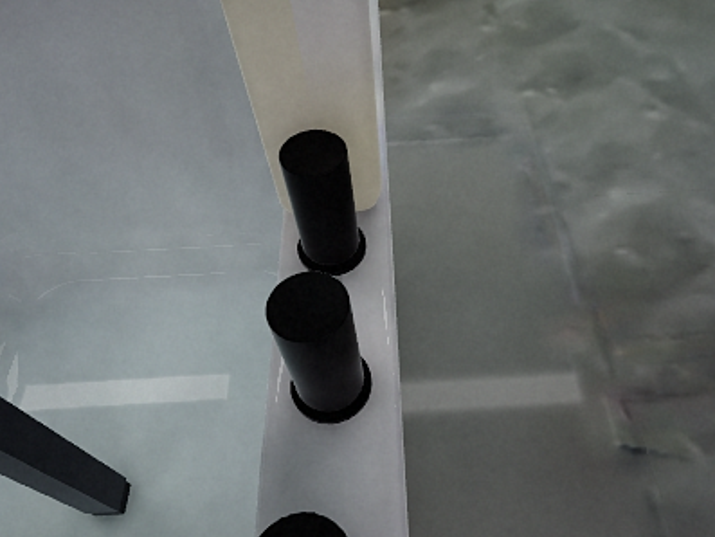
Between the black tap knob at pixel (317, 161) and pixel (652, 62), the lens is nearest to the black tap knob at pixel (317, 161).
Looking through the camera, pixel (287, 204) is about 375 mm away.
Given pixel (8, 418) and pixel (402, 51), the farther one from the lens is pixel (402, 51).
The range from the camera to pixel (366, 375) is 307 mm.
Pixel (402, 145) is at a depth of 1264 mm.
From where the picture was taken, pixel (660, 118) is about 1249 mm away.
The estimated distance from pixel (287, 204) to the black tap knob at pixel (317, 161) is 86 mm.
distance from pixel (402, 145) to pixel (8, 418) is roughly 941 mm
